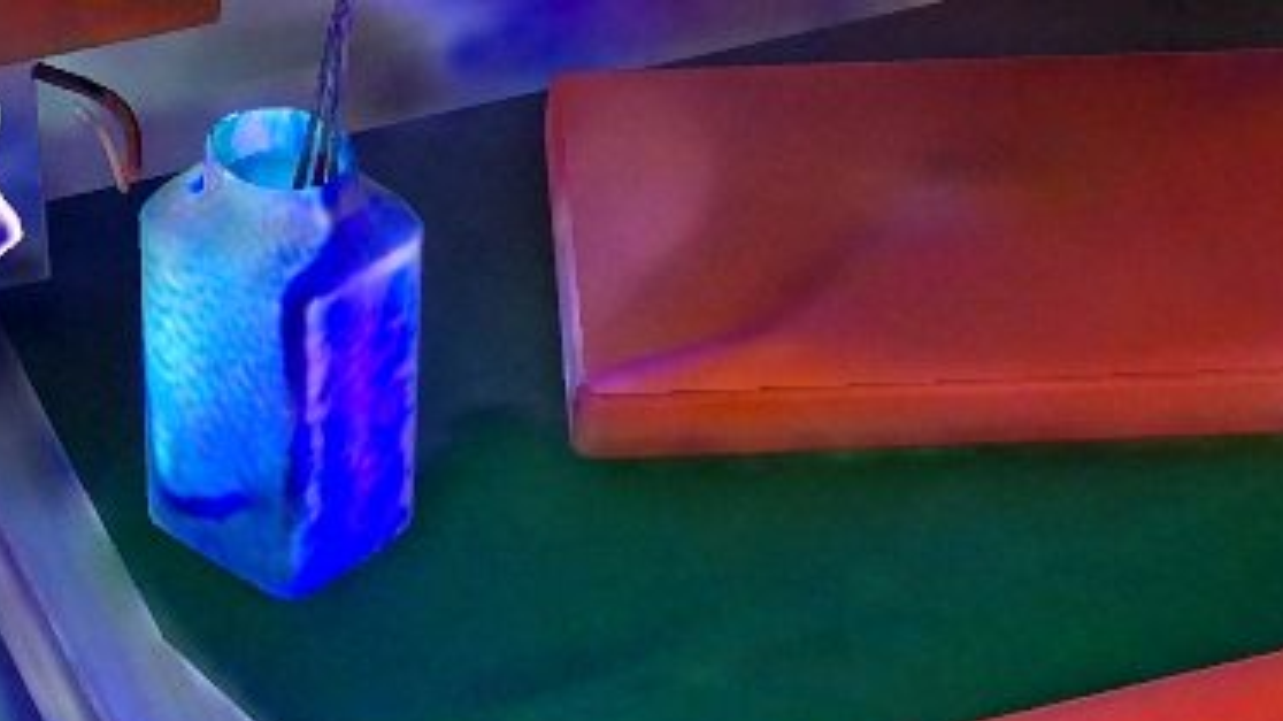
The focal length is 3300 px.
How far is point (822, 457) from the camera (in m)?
0.962
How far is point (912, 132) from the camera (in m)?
1.047
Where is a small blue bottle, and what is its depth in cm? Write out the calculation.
Location: (253, 267)
Edge pixels: (282, 107), (282, 596)
Apparent size = 596 − 107 = 489 px
Actual size ≈ 13.5 cm
Depth = focal length × actual size / apparent size = 3300 × 13.5 / 489 = 91.1 cm
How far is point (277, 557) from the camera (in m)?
0.908
